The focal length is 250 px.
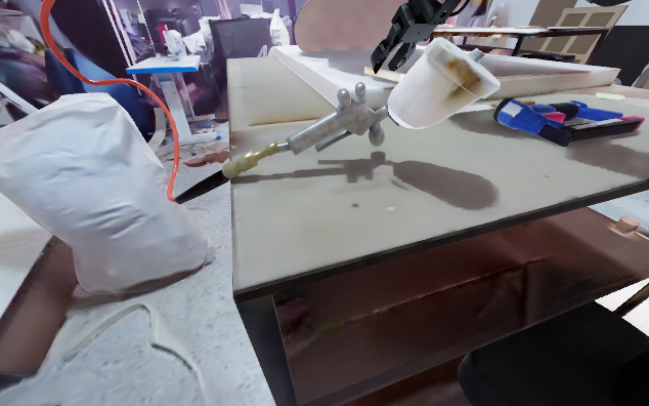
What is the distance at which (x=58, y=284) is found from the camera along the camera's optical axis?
1.188 metres

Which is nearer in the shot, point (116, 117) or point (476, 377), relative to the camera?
point (476, 377)

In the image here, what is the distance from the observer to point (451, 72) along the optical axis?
0.246 m

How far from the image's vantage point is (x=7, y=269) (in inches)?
40.06

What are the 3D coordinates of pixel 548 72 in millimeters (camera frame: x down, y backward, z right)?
(-384, -722, 657)

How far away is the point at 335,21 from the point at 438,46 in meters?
1.080

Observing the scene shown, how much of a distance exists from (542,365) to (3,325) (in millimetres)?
1916

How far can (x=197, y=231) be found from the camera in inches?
53.07

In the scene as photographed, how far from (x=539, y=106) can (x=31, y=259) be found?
6.276ft

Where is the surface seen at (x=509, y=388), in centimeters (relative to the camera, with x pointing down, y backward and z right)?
(51.3, -68.6, 51.3)

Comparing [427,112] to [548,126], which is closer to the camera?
[427,112]

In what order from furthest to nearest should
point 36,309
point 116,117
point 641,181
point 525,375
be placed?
1. point 36,309
2. point 116,117
3. point 525,375
4. point 641,181

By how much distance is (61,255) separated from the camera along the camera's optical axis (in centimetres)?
127.1

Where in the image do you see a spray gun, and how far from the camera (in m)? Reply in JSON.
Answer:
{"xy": [443, 95], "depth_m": 0.267}

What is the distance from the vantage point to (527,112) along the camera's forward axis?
460mm

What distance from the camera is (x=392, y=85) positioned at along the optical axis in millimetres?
594

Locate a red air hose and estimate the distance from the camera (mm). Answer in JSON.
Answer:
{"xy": [44, 25], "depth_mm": 320}

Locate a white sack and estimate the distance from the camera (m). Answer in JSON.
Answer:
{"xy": [69, 177], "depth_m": 0.881}

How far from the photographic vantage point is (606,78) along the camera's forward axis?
0.761m

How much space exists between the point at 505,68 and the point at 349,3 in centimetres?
64.2
